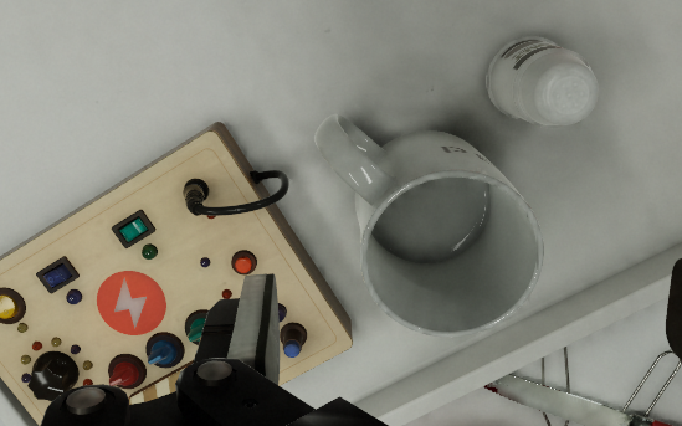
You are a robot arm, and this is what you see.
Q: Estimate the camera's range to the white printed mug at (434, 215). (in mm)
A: 412
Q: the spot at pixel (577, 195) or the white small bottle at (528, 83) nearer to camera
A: white small bottle at (528, 83)
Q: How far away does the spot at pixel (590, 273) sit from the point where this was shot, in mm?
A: 433
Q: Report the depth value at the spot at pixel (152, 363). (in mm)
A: 393
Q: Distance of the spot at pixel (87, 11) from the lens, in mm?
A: 383
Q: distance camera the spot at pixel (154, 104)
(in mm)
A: 398
